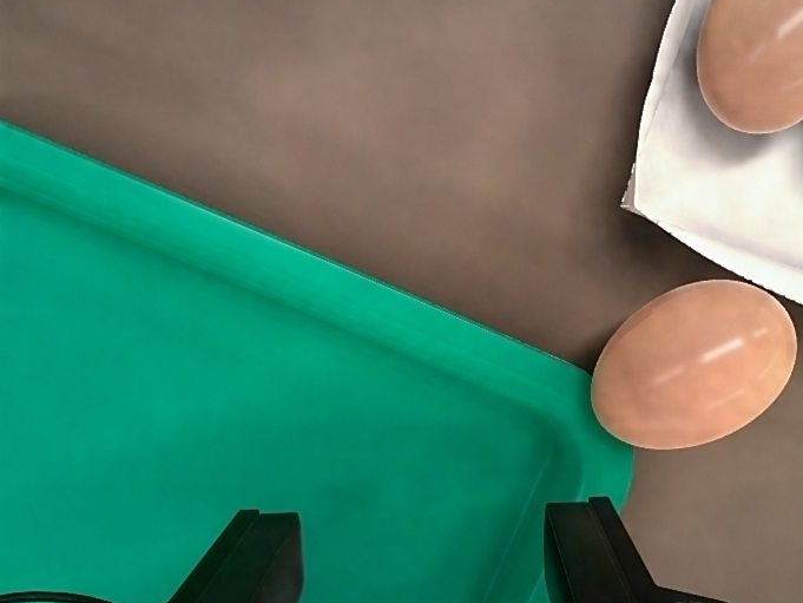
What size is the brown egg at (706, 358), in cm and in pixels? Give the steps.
Actual size ≈ 5.7 cm
Edges: (595, 414), (789, 317)
Size in pixels = √((789 − 595)² + (414 − 317)²) = 217 px
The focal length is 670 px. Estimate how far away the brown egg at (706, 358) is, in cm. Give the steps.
Depth = focal length × actual size / size in pixels = 670 × 5.7 / 217 = 17.6 cm
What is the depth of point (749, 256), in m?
0.22
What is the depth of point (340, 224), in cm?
22.3
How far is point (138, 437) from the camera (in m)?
0.23
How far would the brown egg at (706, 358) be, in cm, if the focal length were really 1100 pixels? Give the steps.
Depth = focal length × actual size / size in pixels = 1100 × 5.7 / 217 = 28.9 cm
